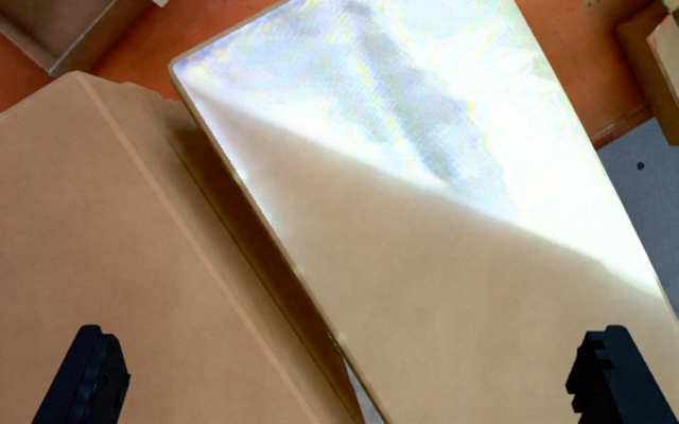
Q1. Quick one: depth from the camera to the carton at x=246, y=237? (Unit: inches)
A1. Somewhere near 11.9 in.

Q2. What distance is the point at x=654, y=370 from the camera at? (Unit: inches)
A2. About 8.6 in from the camera.

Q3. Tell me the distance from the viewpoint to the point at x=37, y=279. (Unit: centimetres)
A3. Roughly 19.1 cm from the viewpoint.

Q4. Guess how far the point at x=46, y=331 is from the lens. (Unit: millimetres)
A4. Depth: 193 mm.

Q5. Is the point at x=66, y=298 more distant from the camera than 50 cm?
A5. No

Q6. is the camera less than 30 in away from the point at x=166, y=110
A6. Yes

